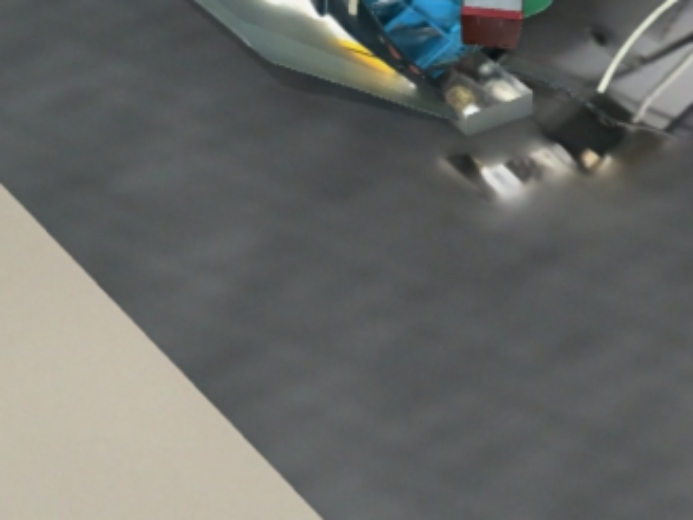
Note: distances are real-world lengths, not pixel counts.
Query: what is distance between the point at (495, 110) and the point at (550, 85)
Use a full sentence.
Result: The straight-line distance between the point at (495, 110) and the point at (550, 85) is 2 inches.
Query: The point at (444, 17) vs the point at (478, 3): is the first one farther from the camera?
Result: Yes.
Query: I need to know which is nearer the camera, the point at (472, 13) or the point at (499, 89). Use a full sentence.
Result: When the point at (472, 13) and the point at (499, 89) are compared by distance to the camera, the closer is the point at (472, 13).
Query: Depth estimate for the point at (432, 22), please. Use a full sentence.
Result: In this image, the depth of the point at (432, 22) is roughly 34 inches.
Query: Tell me the distance from the viewpoint to the point at (550, 85). Tell me briefly.
Result: The depth of the point at (550, 85) is 33 inches.
Query: Tell me the distance between the point at (444, 17) and the point at (478, 3). Use a full sentence.
Result: A straight line from the point at (444, 17) to the point at (478, 3) would be 8 inches long.
Query: So how far is the point at (432, 22) from the point at (499, 89)? Use a full sentence.
Result: The distance of the point at (432, 22) from the point at (499, 89) is about 4 inches.
Query: Find the distance between the point at (495, 110) and the camera. Use a full sentence.
Result: Along the camera's viewing axis, the point at (495, 110) is 32 inches out.
